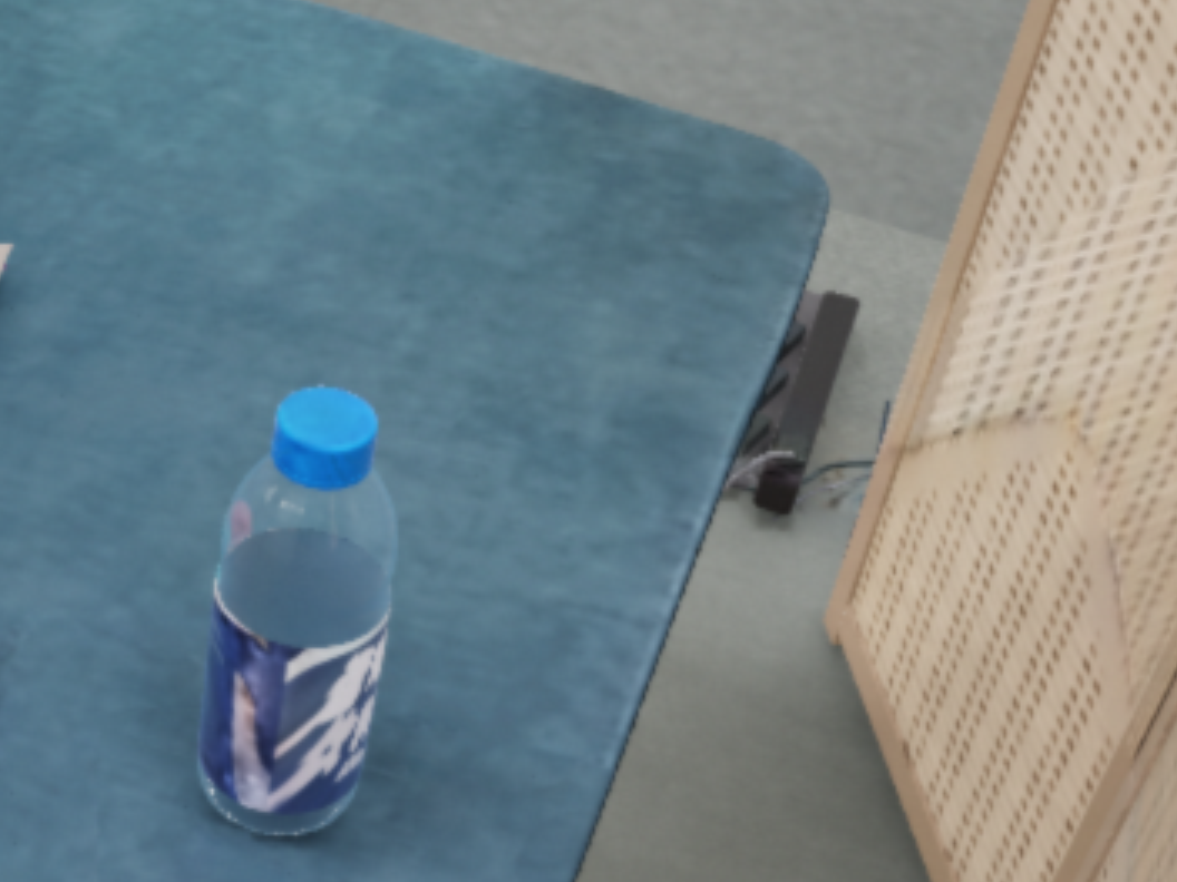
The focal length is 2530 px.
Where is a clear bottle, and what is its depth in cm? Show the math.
Pixel: (302, 746)
Edge pixels: (207, 635), (380, 658)
Size in pixels = sqrt((380 - 207)**2 + (658 - 635)**2) = 175 px
Actual size ~ 6.9 cm
Depth = focal length * actual size / size in pixels = 2530 * 6.9 / 175 = 99.8 cm
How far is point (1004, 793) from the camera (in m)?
1.93
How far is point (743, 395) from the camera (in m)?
1.31
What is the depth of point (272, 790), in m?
1.03
